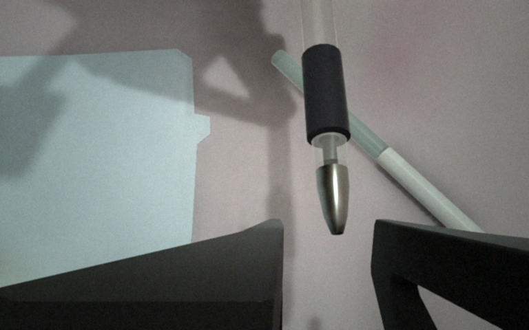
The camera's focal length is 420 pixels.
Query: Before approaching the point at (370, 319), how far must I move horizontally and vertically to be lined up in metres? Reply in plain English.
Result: Aligning the claw with the point at (370, 319) in the gripper's own frame takes 0.025m to the right and 0.054m down.
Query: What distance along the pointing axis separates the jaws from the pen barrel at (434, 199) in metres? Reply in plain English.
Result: Along the tool axis, the pen barrel at (434, 199) sits beyond the tool tip by 0.068m.
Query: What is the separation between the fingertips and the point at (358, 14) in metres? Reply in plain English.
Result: The gap from the gripper tips to the point at (358, 14) is around 0.167m.
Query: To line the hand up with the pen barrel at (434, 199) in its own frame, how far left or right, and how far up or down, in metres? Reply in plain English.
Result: The in-plane displacement from the gripper axis to the pen barrel at (434, 199) amounts to 0.054m to the right and 0.016m down.
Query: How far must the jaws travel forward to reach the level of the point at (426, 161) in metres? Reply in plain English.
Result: The point at (426, 161) lies ahead of the gripper tips, along the gripper axis, by 0.089m.
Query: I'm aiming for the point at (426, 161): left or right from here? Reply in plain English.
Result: Measured against the claw, the point at (426, 161) lies right.
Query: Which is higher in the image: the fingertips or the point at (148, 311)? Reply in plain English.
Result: In the image, the fingertips appear higher than the point at (148, 311).
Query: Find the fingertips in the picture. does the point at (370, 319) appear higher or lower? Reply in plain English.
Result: In the picture, the point at (370, 319) appears lower than the fingertips.
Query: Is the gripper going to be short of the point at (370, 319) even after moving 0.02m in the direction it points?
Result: yes
